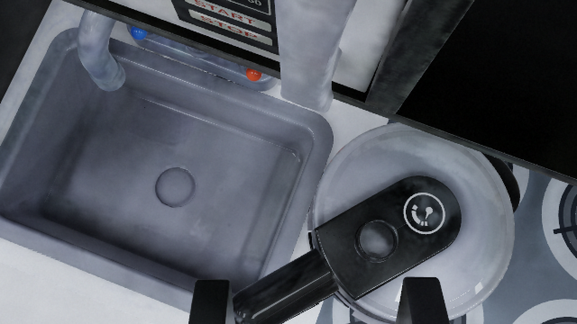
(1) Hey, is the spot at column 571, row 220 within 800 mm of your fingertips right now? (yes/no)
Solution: yes
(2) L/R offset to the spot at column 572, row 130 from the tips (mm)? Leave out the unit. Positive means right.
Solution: +118
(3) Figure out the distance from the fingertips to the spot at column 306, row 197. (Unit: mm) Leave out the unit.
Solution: 317
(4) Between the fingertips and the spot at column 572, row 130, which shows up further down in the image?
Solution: the fingertips
